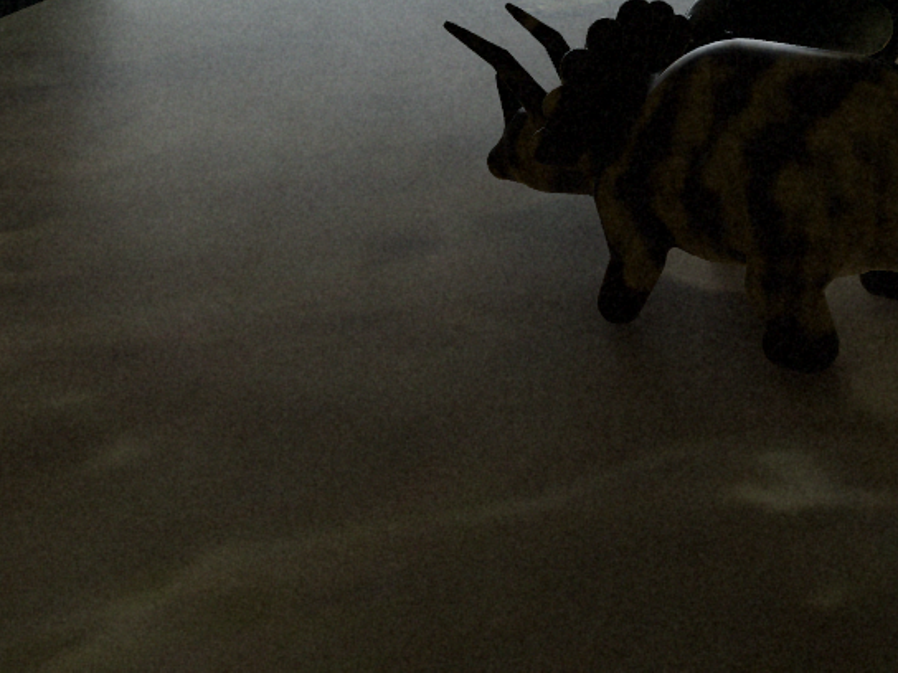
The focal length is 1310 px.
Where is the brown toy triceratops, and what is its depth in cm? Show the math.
Pixel: (776, 207)
Edge pixels: (762, 344), (840, 53)
Size in pixels = √((840 - 762)² + (344 - 53)²) = 301 px
Actual size ≈ 4.9 cm
Depth = focal length × actual size / size in pixels = 1310 × 4.9 / 301 = 21.3 cm
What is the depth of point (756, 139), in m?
0.206
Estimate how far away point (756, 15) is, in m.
0.318
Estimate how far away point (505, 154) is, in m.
0.257
